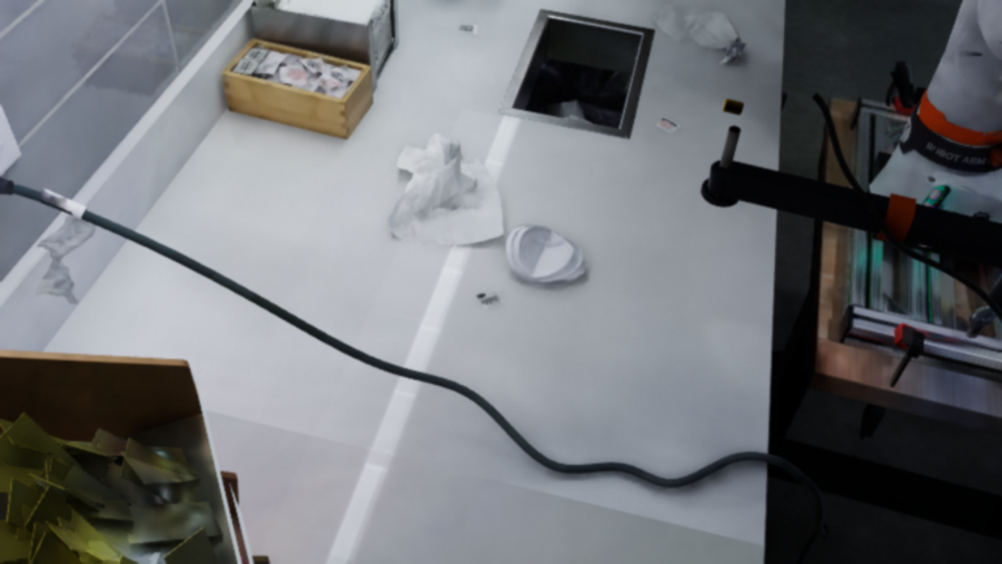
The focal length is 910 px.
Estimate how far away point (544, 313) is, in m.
1.03
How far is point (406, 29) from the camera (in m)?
1.41
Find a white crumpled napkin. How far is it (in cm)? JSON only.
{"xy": [411, 214], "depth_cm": 110.8}
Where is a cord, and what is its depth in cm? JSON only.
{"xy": [505, 427], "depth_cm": 87.8}
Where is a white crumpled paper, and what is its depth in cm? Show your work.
Location: (693, 21)
Edge pixels: (655, 20), (736, 33)
Size in pixels = √((736 - 655)² + (33 - 20)²) = 82 px
Physical size ≈ 13.0 cm
Depth = focal length × physical size / size in pixels = 910 × 13.0 / 82 = 144.3 cm
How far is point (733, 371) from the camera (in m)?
0.99
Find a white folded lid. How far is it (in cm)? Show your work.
Location: (555, 253)
Edge pixels: (506, 253), (583, 253)
Size in pixels = 583 - 506 = 77 px
Physical size ≈ 9.1 cm
Depth = focal length × physical size / size in pixels = 910 × 9.1 / 77 = 107.5 cm
